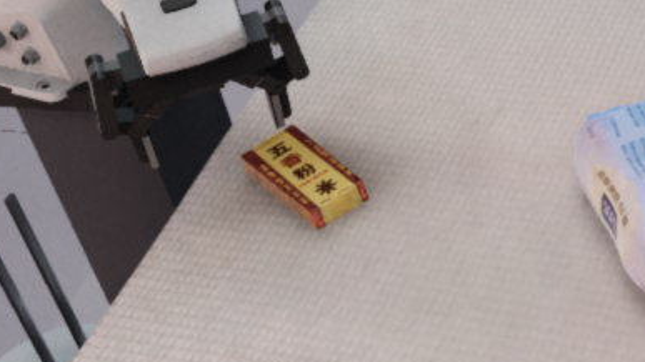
**Estimate depth: the point at 149,55. Report lengths in metres. Roughly is fine.**
about 0.9m

**In this picture, how far from the camera is the point at 120,234 (metres)? Roughly is fine.**
about 1.6m

**How far is the point at 339,170 to the point at 120,234 (metres)? Roughly is fine.**
about 0.4m

**Depth of the point at 140,211 from the viewer (metres)? Roughly is fine.**
about 1.6m

**Let me check the distance from the point at 140,211 to the point at 149,55. Report lengths in metres. Roughly is fine.**
about 0.7m

